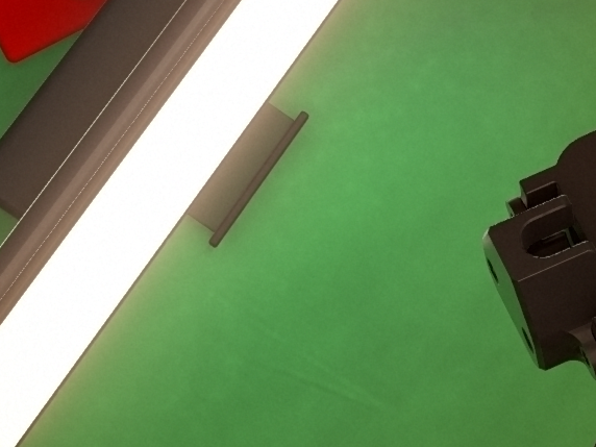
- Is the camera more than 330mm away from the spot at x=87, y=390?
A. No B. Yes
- B
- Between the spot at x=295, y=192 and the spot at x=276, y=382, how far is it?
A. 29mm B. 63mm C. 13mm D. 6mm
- B
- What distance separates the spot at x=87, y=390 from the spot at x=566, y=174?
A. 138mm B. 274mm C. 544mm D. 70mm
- B
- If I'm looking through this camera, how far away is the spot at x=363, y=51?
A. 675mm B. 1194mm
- A
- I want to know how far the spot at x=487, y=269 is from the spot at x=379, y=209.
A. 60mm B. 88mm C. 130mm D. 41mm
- D
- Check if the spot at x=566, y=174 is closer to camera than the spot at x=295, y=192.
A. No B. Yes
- B
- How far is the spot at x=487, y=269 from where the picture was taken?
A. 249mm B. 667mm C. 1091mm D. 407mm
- B
